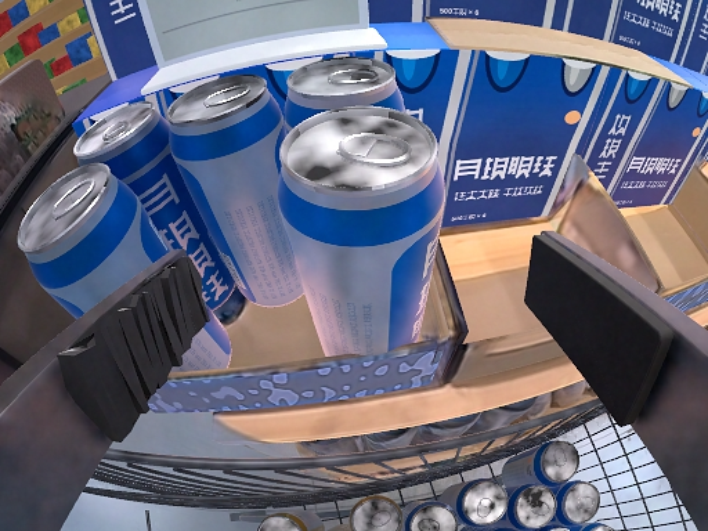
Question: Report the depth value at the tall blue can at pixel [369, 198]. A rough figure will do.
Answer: roughly 10 centimeters

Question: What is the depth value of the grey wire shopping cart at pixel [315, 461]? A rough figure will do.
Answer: roughly 19 centimeters

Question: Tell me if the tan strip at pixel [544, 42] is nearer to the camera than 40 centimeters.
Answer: yes

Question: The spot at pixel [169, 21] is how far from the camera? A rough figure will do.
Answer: roughly 16 centimeters

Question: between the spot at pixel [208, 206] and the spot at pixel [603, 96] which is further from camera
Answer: the spot at pixel [603, 96]

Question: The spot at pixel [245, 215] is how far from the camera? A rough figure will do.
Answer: roughly 18 centimeters

